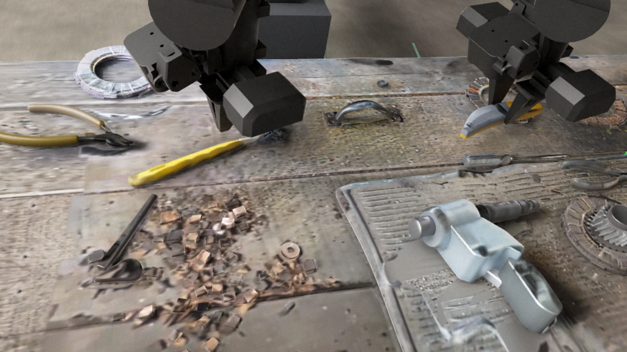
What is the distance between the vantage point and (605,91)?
1.667 ft

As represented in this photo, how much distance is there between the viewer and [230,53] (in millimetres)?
446

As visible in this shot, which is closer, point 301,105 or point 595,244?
point 301,105

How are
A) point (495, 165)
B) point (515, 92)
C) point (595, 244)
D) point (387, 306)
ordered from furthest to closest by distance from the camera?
point (515, 92) > point (495, 165) > point (595, 244) > point (387, 306)

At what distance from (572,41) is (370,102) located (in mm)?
241

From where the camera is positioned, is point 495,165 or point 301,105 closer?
point 301,105

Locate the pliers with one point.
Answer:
(111,138)

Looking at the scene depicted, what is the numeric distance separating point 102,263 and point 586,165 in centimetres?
54.3

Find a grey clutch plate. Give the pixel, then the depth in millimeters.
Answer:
[479, 86], 725 millimeters

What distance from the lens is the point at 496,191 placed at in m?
0.577

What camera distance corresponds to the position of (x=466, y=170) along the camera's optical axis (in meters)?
0.591

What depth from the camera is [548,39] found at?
0.514 meters

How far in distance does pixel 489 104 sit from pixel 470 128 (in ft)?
0.218

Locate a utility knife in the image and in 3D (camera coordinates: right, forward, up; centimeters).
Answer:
[480,115], at (19.2, 60.2, 7.0)

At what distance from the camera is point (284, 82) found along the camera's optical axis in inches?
17.42

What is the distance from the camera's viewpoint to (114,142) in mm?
546

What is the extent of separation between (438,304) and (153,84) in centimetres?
30.9

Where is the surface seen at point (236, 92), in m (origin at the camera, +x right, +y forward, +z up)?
(-0.063, 0.428, 0.068)

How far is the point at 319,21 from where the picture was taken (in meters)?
0.826

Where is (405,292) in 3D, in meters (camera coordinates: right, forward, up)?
(0.082, 0.469, -0.104)
